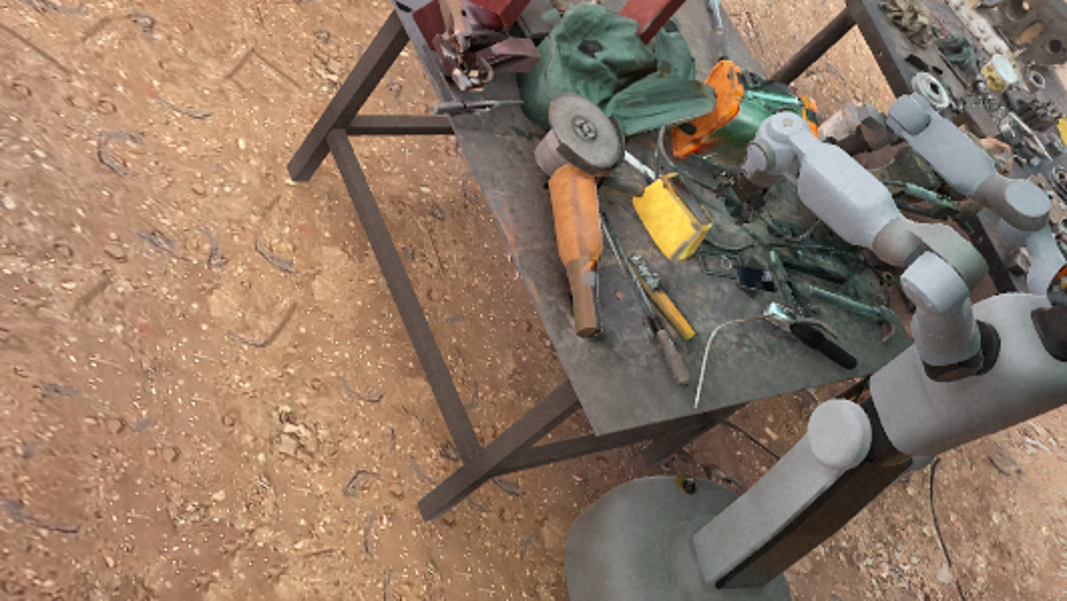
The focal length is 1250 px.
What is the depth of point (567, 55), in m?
2.55
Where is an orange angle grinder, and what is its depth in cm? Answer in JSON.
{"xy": [585, 167], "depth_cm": 239.5}
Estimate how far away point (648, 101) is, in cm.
269.5
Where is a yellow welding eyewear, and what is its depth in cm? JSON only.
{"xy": [680, 212], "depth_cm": 255.3}
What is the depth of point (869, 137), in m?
2.84
